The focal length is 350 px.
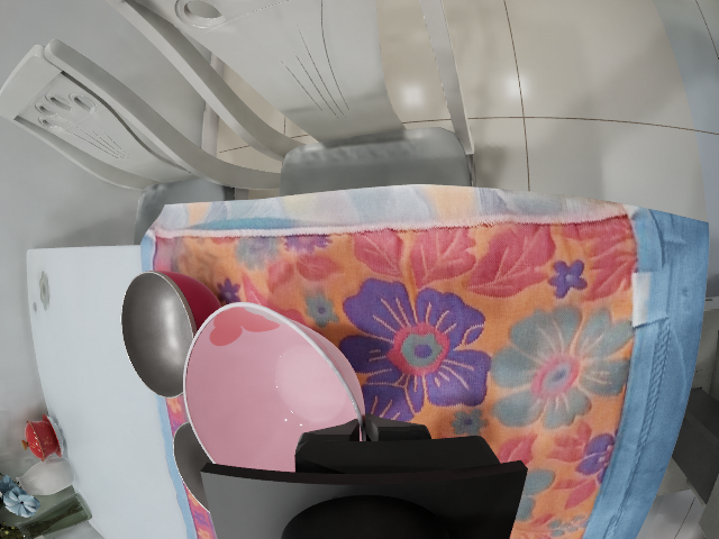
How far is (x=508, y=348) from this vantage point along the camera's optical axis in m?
0.242

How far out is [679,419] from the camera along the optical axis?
18.7 centimetres

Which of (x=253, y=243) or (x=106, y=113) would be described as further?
(x=106, y=113)

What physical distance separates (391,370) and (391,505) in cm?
18.8

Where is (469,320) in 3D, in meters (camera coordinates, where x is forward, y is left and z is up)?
(0.251, -0.081, -0.038)

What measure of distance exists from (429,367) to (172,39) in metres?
0.514

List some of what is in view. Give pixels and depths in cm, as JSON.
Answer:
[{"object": "white vase", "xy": [60, 474], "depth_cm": 54.9}, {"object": "green glass vase", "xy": [73, 508], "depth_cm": 55.1}, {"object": "white chair", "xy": [200, 182], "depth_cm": 74.2}, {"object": "artificial flowers", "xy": [36, 502], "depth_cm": 45.0}, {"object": "red tea cup", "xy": [43, 438], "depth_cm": 52.9}]

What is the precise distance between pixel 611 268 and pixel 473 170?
64.4 centimetres

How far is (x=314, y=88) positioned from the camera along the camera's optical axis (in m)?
0.464

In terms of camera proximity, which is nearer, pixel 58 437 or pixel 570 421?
pixel 570 421

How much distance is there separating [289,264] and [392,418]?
158 mm

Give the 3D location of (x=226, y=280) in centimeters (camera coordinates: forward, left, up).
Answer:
(32.9, 13.1, -1.0)

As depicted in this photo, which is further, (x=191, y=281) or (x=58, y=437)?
(x=58, y=437)

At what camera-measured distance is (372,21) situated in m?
0.343

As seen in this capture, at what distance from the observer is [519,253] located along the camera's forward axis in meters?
0.234

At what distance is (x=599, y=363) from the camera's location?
214 millimetres

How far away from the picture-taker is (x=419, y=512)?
86 millimetres

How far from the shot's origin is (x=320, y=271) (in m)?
0.292
